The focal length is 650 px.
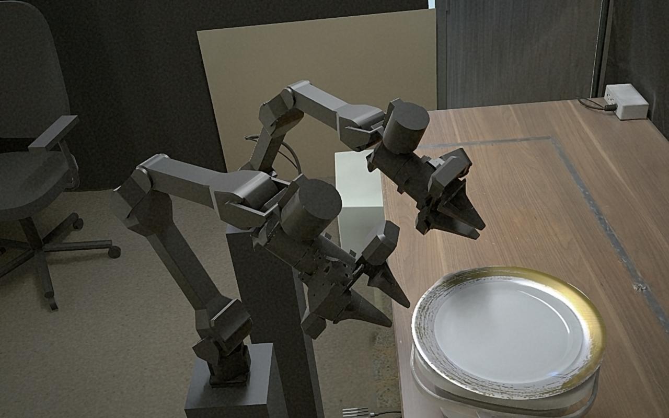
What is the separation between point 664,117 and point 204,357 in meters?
1.31

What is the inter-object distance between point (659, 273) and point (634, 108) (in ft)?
2.14

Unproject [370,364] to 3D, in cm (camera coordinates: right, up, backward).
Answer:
(12.6, -54.8, -227.4)

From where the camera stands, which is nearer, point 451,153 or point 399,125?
point 399,125

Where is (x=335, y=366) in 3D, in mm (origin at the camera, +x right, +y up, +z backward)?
(3, -555, -2286)

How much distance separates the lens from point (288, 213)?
2.568 ft

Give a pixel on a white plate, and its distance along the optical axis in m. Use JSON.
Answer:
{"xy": [542, 340], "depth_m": 0.878}

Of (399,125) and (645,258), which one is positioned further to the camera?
(645,258)

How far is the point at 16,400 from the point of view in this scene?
229.6 centimetres

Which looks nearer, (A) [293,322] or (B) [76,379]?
(A) [293,322]

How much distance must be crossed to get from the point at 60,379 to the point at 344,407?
3.463 ft

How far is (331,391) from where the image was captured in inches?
86.40

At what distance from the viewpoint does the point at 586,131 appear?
173.1cm

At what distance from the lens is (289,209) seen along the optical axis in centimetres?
78.0

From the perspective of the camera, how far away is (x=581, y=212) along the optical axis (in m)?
1.44

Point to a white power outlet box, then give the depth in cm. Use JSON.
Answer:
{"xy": [625, 95], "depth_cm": 178.5}

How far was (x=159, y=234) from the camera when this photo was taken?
100.0cm

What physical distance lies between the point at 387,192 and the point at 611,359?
666 mm

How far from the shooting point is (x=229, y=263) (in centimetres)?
283.3
